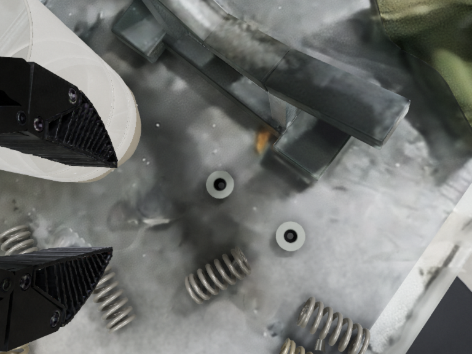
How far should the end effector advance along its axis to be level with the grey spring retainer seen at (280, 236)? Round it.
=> 0.14 meters
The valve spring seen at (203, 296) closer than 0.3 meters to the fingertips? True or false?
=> true
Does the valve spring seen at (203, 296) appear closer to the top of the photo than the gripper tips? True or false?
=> false
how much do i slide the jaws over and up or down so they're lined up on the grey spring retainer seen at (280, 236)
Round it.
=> right by 0.10 meters, then down by 0.02 meters
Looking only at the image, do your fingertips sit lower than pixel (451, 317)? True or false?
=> false
